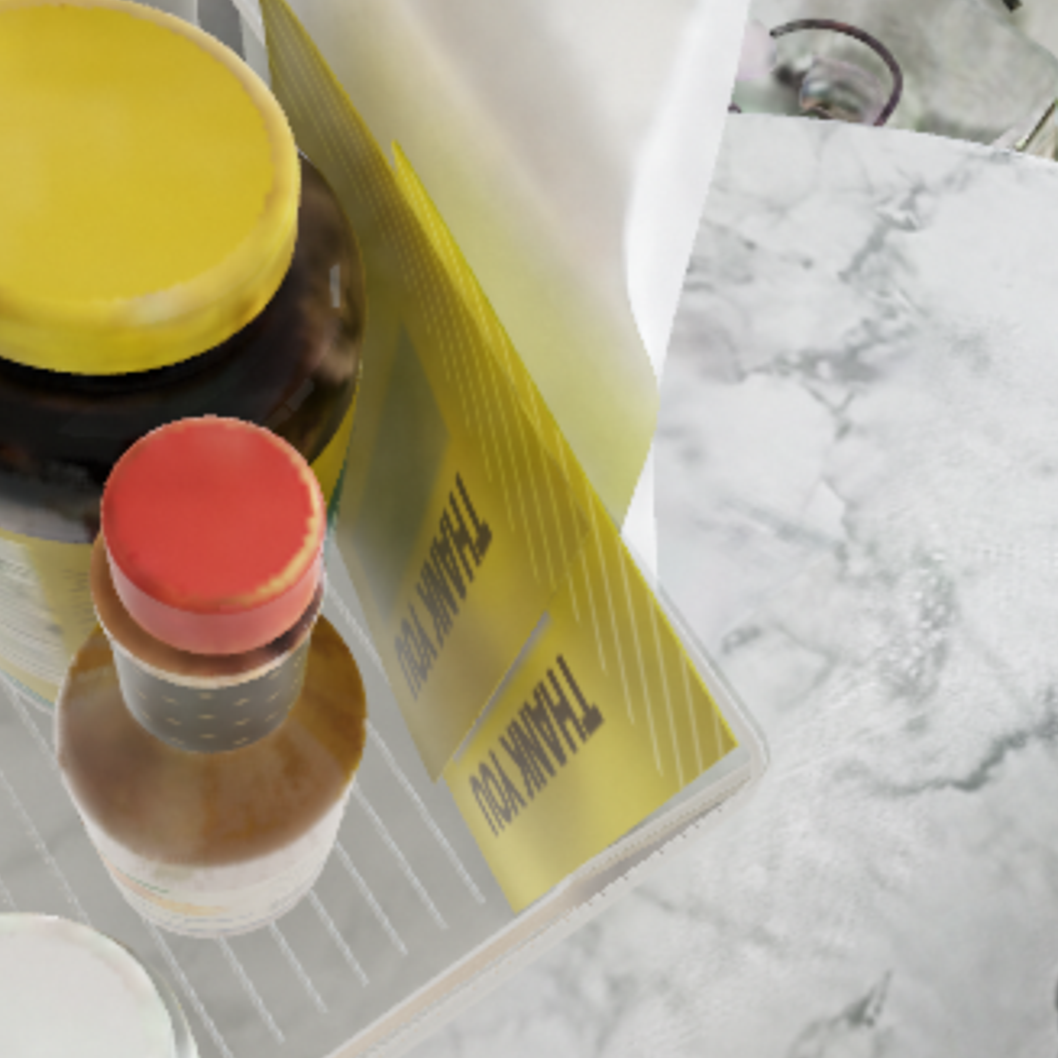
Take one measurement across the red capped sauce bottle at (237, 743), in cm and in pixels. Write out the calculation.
Real span ≈ 4.6 cm
Edge pixels: (55, 724), (361, 756)
Span in pixels = √((361 − 55)² + (756 − 724)²) = 308 px
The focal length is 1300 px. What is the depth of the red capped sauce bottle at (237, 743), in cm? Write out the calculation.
Distance = focal length × real span / span in pixels = 1300 × 4.6 / 308 = 19.4 cm
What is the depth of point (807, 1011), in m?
0.33
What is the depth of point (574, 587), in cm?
20.5
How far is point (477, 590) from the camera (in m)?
0.24
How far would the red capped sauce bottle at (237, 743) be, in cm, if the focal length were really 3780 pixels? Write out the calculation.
Distance = focal length × real span / span in pixels = 3780 × 4.6 / 308 = 56.5 cm
